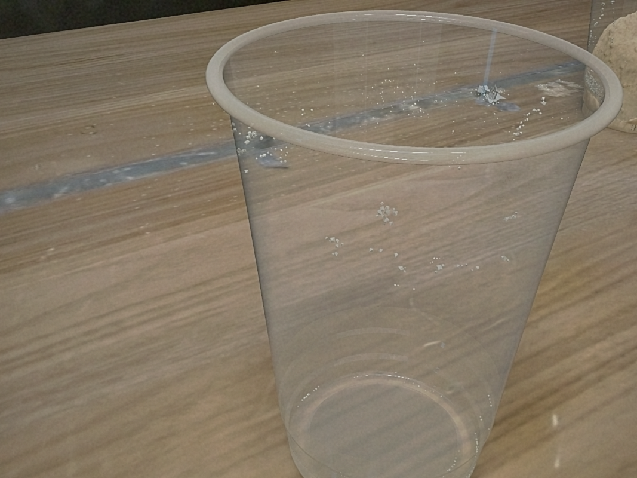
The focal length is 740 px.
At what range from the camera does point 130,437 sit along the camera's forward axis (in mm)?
239

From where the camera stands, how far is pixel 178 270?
0.318 m

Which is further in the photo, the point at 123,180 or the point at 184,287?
the point at 123,180

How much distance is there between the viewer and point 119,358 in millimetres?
271

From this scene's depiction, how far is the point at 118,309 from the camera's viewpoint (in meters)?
0.295

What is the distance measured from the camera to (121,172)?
1.294 ft

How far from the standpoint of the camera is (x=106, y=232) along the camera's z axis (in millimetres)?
344

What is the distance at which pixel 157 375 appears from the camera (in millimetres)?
264

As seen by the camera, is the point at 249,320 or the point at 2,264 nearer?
the point at 249,320

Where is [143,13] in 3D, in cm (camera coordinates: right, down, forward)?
(-15.0, -19.4, 64.2)

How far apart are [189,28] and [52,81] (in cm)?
14.5

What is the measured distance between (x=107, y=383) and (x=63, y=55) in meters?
0.365

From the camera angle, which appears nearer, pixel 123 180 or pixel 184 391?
pixel 184 391

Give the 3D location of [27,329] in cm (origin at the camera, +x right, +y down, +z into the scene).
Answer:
(-11.1, 3.4, 28.5)

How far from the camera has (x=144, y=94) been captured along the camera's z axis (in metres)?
0.490

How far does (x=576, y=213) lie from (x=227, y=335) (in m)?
0.187

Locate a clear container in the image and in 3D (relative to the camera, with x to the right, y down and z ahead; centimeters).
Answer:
(477,129), at (4.6, -3.2, 21.6)

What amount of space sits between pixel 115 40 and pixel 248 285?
13.76 inches
